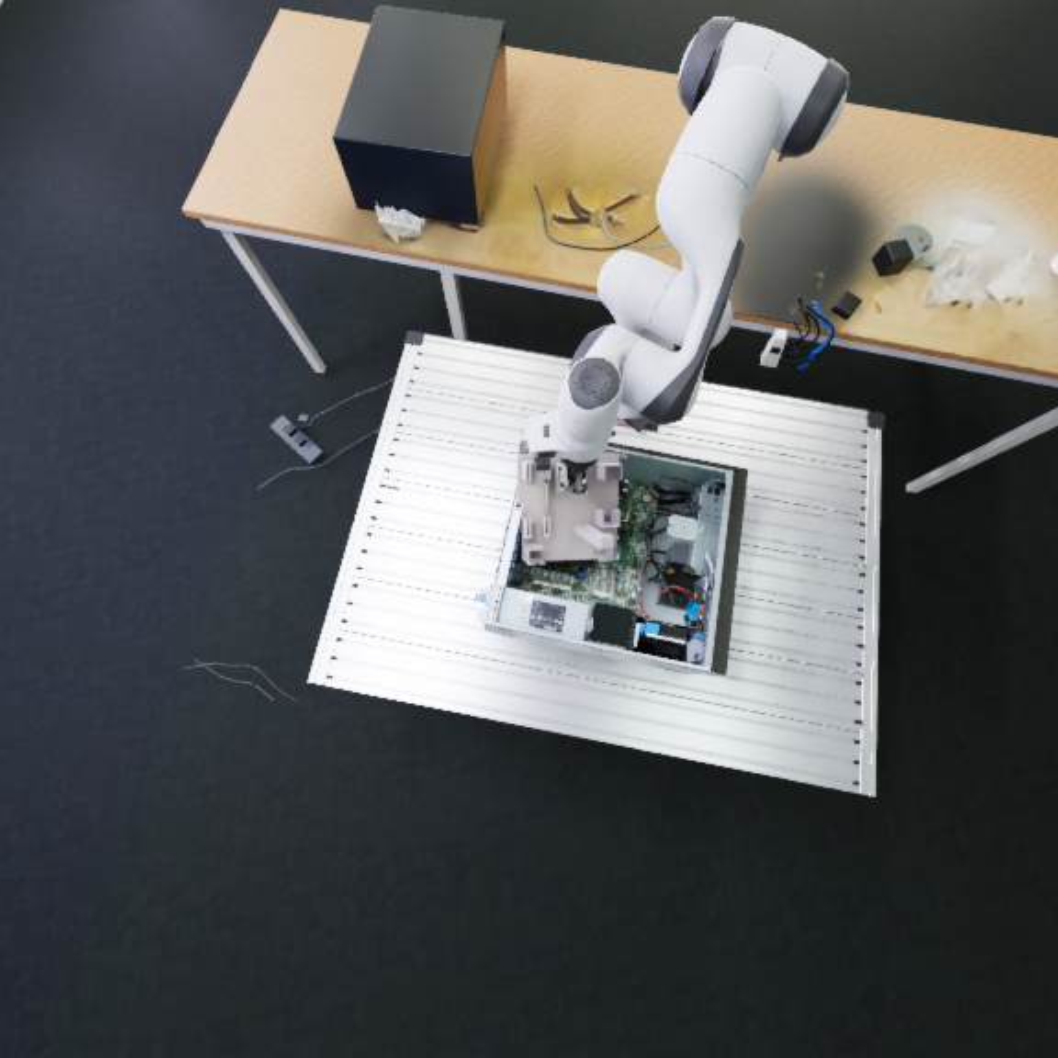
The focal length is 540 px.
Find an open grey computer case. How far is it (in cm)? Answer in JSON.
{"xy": [669, 636], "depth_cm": 102.9}
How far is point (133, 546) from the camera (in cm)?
201.6
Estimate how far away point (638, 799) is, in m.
1.800
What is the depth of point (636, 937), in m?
1.694
